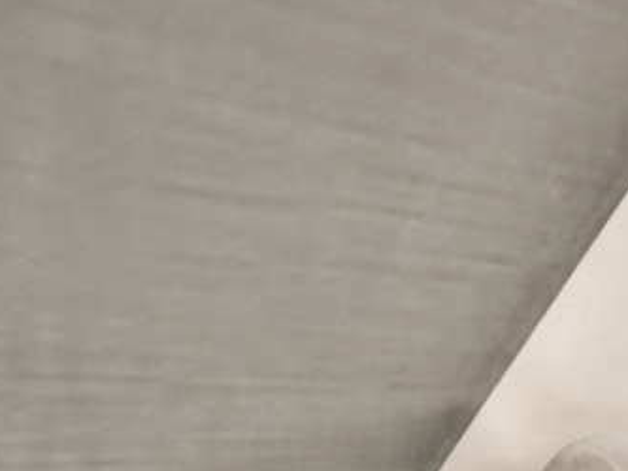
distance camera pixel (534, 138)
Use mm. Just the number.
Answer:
163
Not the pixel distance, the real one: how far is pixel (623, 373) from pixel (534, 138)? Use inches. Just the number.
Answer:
2.6
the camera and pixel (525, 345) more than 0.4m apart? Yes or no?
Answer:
No.
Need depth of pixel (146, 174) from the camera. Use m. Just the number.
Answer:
0.136
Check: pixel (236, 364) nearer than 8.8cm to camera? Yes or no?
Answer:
No.
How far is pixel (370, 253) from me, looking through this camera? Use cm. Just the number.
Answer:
16.6
